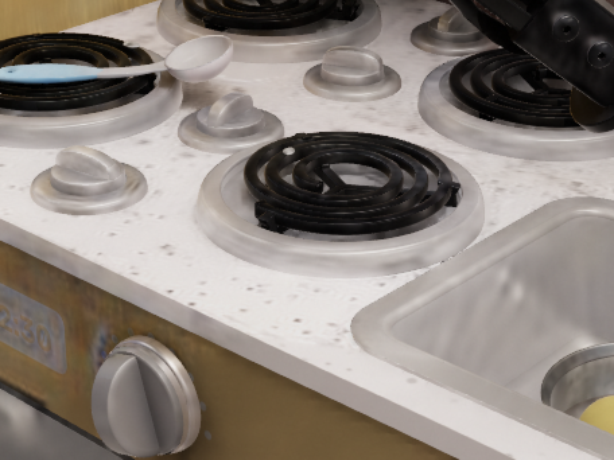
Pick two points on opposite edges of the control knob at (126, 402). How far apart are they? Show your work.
True size ≈ 3.8 cm
Edge pixels: (91, 402), (179, 402)
Size in the image = 179 - 91 = 88 px
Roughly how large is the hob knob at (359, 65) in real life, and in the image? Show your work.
True size ≈ 3.5 cm
Edge pixels: (322, 65), (383, 65)
Size in the image = 383 - 322 = 61 px
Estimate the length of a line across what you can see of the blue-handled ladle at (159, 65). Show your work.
True size ≈ 9.7 cm
Edge pixels: (45, 83), (232, 54)
Size in the image = √((232 - 45)² + (83 - 54)²) = 189 px
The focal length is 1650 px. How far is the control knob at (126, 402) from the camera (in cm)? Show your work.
Distance = focal length · true size / size in the image = 1650 · 3.8 / 88 = 71.2 cm
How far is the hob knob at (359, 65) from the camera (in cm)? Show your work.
Distance = focal length · true size / size in the image = 1650 · 3.5 / 61 = 94.7 cm
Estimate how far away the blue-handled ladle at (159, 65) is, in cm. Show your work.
Distance = focal length · true size / size in the image = 1650 · 9.7 / 189 = 84.7 cm
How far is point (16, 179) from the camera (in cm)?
79.4
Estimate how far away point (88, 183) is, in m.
0.767
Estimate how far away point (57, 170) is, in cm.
77.8
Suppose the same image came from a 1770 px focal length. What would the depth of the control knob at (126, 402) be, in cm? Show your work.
Distance = focal length · true size / size in the image = 1770 · 3.8 / 88 = 76.4 cm
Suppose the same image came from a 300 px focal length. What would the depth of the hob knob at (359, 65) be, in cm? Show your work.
Distance = focal length · true size / size in the image = 300 · 3.5 / 61 = 17.2 cm
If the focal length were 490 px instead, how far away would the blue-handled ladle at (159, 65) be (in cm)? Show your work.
Distance = focal length · true size / size in the image = 490 · 9.7 / 189 = 25.1 cm
